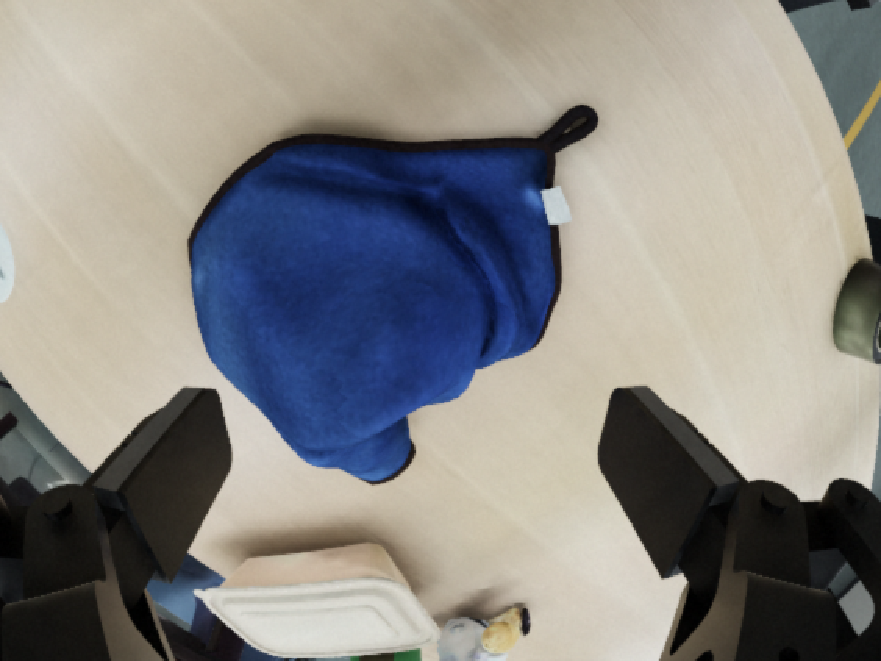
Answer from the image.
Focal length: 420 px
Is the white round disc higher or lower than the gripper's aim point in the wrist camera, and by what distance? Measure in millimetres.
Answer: up by 10 mm
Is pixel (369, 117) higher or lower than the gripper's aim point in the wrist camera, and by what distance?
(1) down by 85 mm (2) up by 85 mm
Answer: (2) up by 85 mm
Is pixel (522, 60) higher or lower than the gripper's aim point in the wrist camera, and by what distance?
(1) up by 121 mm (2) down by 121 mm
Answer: (1) up by 121 mm
